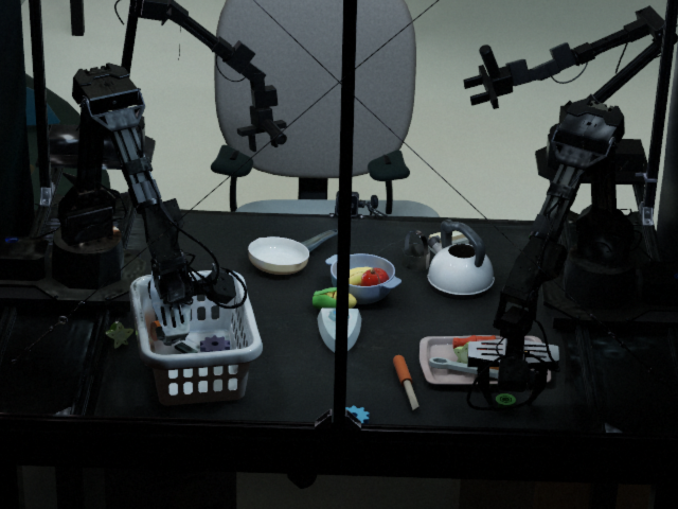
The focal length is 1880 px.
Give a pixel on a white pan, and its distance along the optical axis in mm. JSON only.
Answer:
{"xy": [283, 263], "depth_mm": 3569}

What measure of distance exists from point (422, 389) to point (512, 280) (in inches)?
11.42

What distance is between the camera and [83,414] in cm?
312.5

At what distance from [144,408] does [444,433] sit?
0.505 meters

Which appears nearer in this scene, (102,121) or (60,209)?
(102,121)

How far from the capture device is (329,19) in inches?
166.00

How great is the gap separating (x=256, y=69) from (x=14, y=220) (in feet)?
1.883

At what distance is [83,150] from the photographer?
10.755ft

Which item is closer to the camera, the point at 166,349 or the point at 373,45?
the point at 166,349

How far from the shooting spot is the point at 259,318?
3.405 m

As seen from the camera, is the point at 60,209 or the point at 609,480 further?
the point at 60,209

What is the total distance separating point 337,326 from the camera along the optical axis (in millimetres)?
2982

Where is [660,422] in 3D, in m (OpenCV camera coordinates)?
(0.539, 0.282, 3.157)

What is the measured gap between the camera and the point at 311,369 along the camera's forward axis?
326.7cm

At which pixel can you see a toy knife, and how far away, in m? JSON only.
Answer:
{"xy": [407, 380], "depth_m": 3.216}

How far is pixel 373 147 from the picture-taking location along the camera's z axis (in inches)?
170.58

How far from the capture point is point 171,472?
3869 millimetres

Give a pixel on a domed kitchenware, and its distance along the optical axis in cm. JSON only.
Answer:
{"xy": [470, 275], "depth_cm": 346.1}

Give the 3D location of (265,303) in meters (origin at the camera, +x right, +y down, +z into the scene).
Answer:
(-0.135, 0.090, 3.450)

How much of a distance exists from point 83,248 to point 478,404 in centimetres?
76.8
